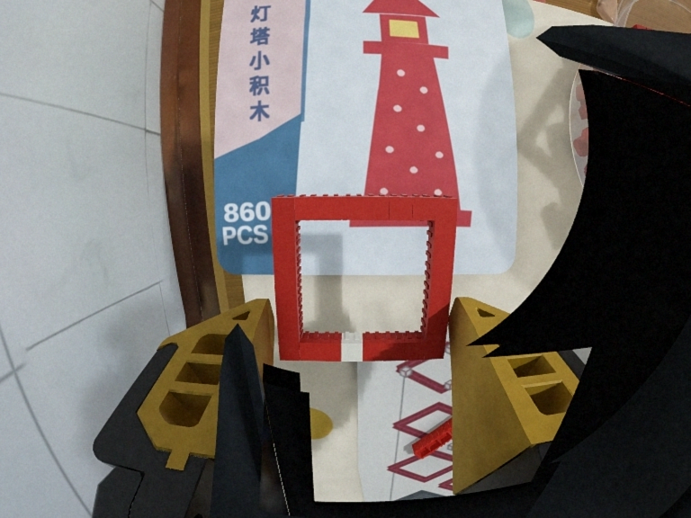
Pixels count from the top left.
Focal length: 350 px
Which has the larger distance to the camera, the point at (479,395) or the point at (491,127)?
The point at (491,127) is farther.
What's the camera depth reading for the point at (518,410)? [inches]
2.4 in.
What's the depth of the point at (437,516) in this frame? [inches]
I'd say 0.8 in.
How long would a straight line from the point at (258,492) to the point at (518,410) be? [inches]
roughly 2.3 in
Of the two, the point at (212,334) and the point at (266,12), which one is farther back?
The point at (266,12) is the more distant one.
